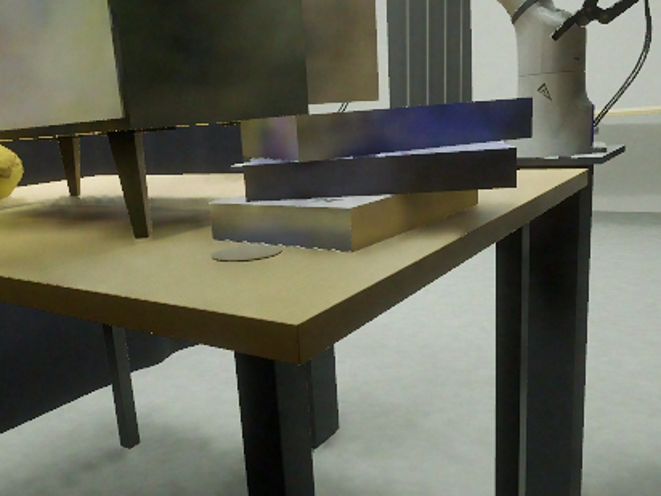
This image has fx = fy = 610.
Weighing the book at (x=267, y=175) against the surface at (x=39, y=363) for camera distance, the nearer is the book at (x=267, y=175).
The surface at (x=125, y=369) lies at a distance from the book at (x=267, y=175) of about 1.22 metres.
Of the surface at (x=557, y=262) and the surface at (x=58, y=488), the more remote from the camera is the surface at (x=58, y=488).
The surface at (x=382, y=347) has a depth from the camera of 2.30 metres.
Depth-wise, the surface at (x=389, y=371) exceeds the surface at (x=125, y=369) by 0.47 metres.
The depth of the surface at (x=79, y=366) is 1.95 metres.
